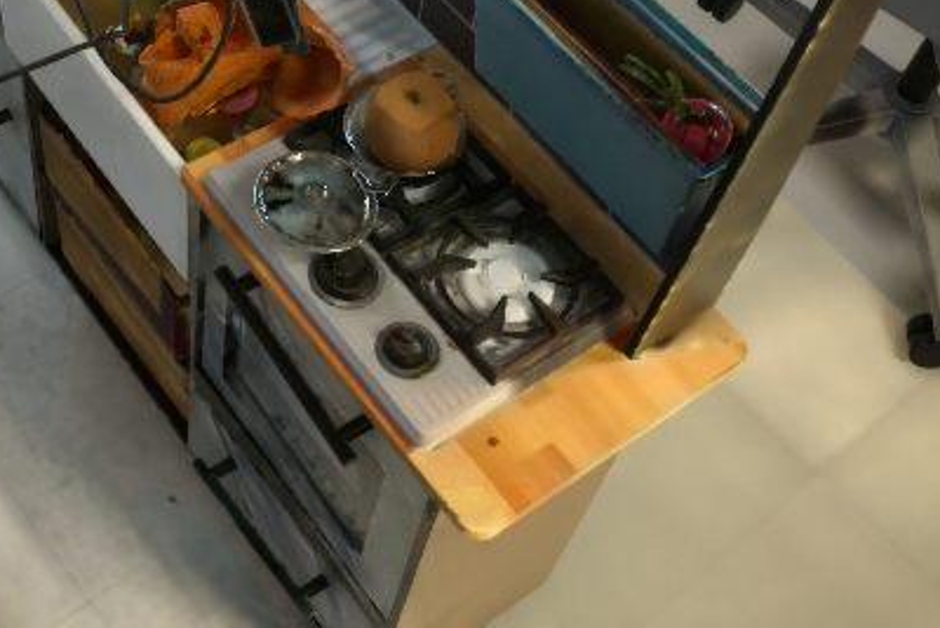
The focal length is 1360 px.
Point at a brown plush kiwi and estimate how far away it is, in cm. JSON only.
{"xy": [410, 111], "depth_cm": 106.8}
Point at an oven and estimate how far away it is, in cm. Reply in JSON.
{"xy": [254, 509], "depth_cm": 143.7}
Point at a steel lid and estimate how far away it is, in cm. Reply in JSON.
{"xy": [313, 198], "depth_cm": 106.4}
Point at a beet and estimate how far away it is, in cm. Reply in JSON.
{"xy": [694, 128], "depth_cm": 98.8}
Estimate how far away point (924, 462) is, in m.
1.709
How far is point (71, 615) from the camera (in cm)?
148.7
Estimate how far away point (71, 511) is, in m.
1.557
